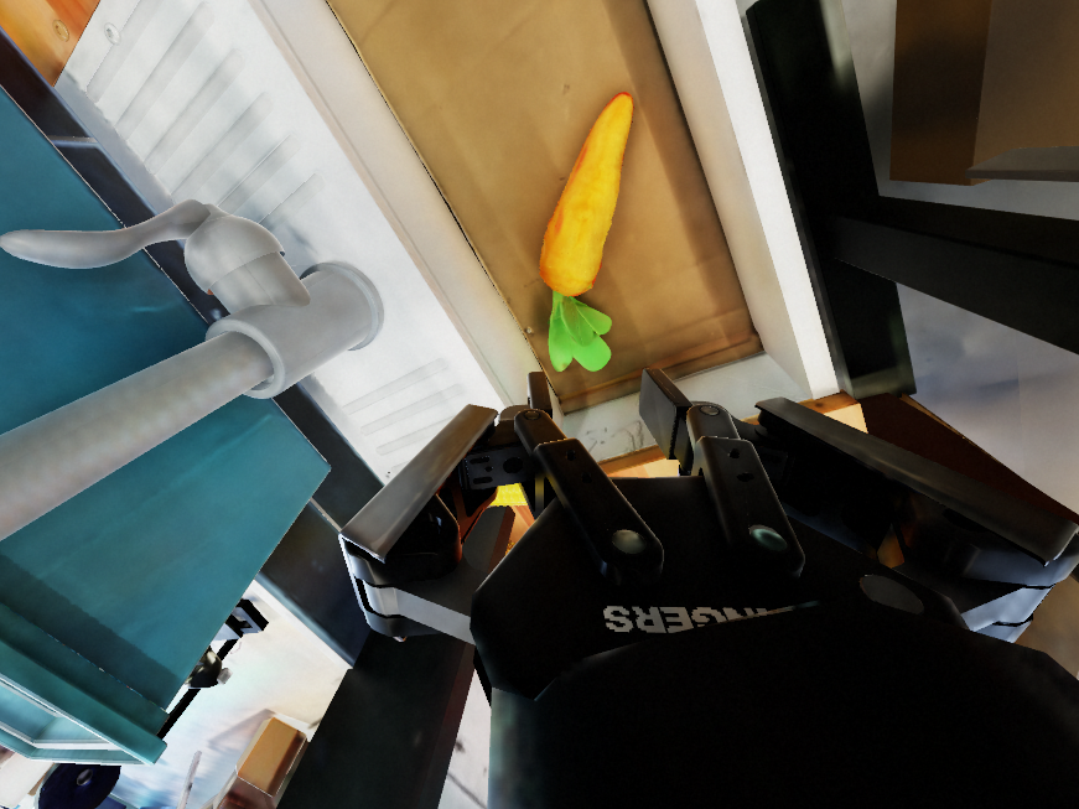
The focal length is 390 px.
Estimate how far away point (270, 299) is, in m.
0.160
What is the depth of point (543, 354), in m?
0.317
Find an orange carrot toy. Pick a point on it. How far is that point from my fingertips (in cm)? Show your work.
Where the fingertips would meet: at (594, 388), depth ≈ 17.1 cm
Orange carrot toy: at (582, 233), depth ≈ 22.4 cm
Forward = object depth − fingertip depth = 22.4 − 17.1 = 5.3 cm
Right of the fingertips ≈ 0.9 cm
Down from the fingertips ≈ -8.9 cm
Distance = √(forward² + right² + down²) = √(5.3² + 0.9² + (-8.9)²) = 10.4 cm
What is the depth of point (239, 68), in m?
0.173
